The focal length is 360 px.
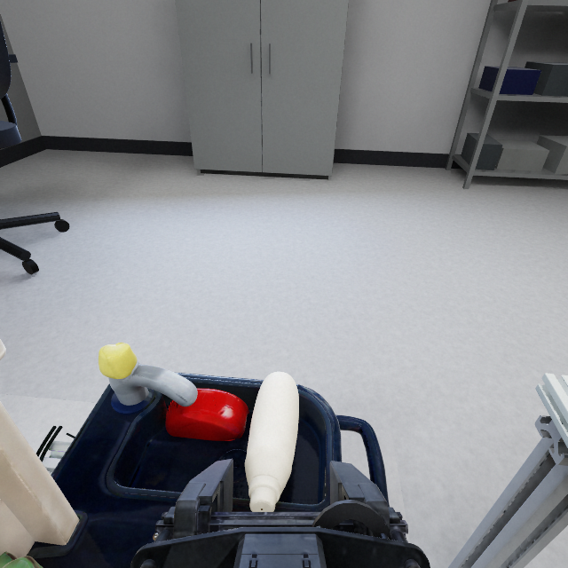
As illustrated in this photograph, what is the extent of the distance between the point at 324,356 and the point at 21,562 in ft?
3.009

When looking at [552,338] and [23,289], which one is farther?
[23,289]

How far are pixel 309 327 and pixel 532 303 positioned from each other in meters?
0.820

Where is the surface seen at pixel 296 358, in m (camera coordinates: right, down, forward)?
(0.037, 0.214, 1.041)

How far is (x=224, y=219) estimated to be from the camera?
71.67 inches

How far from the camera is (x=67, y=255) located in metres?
1.495

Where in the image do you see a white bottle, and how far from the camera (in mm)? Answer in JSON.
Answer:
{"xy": [265, 483], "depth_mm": 193}

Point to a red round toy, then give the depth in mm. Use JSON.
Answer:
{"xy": [224, 417], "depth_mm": 263}

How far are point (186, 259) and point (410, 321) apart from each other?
901 mm

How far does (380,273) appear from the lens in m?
1.428

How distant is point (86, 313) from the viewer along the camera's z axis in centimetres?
118.5

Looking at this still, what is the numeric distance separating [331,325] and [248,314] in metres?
0.275

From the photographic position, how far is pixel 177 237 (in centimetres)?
164.9

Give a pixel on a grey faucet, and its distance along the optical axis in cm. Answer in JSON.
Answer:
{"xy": [121, 379], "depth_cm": 24.6}

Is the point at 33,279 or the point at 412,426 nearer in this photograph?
the point at 412,426

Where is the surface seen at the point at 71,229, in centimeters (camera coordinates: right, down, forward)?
(-100.0, -25.7, 169.3)

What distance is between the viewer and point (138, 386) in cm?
25.8

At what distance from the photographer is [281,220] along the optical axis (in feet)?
5.993

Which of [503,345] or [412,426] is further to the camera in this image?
[503,345]

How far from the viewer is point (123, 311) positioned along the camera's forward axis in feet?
3.939
